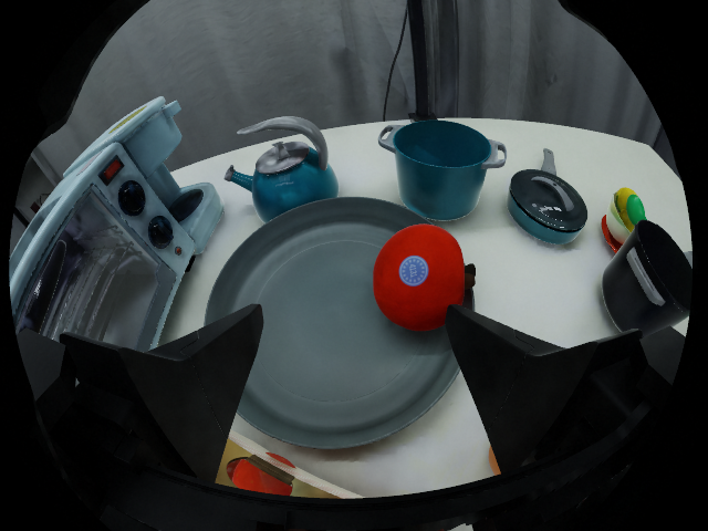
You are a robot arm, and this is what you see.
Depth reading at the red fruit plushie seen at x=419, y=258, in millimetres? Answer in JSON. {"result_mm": 176}
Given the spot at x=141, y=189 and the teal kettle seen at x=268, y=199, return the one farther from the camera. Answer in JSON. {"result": "teal kettle seen at x=268, y=199"}
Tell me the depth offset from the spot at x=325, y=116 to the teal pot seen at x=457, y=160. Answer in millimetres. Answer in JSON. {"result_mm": -564}
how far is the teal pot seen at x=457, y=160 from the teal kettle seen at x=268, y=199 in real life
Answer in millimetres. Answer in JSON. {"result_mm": 254}
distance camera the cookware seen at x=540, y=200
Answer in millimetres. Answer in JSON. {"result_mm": 250}
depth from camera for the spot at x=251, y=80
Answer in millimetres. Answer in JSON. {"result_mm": 727}
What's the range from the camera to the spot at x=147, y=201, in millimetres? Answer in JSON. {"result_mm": 221}
